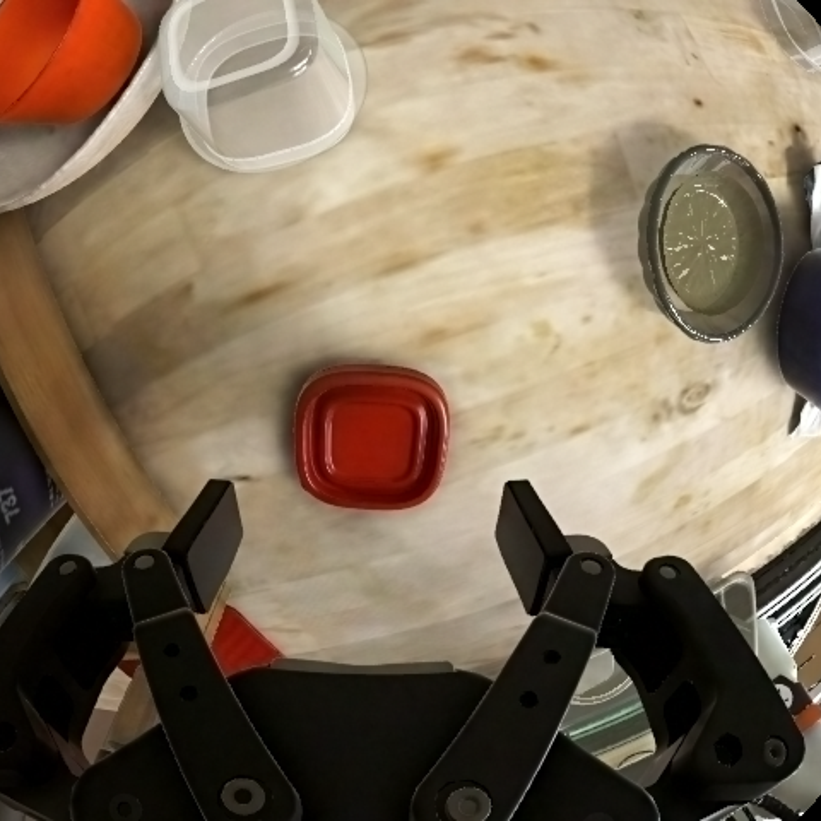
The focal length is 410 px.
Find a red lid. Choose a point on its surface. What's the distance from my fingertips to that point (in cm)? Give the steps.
Where the fingertips would meet: pixel (369, 488), depth ≈ 13.0 cm
Red lid: pixel (377, 413), depth ≈ 17.2 cm
Ahead = object depth - fingertip depth = 17.2 - 13.0 = 4.2 cm
Right of the fingertips ≈ 0.2 cm
Down from the fingertips ≈ -2.4 cm
Distance = sqrt(ahead^2 + right^2 + down^2) = sqrt(4.2^2 + 0.2^2 + (-2.4)^2) = 4.8 cm
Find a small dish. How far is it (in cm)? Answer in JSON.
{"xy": [712, 216], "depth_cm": 13.2}
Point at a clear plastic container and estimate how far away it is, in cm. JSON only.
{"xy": [243, 117], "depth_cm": 9.3}
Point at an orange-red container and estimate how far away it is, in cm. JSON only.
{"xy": [77, 74], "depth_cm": 8.2}
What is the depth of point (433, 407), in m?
0.17
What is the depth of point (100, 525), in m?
0.14
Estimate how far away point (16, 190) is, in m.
0.11
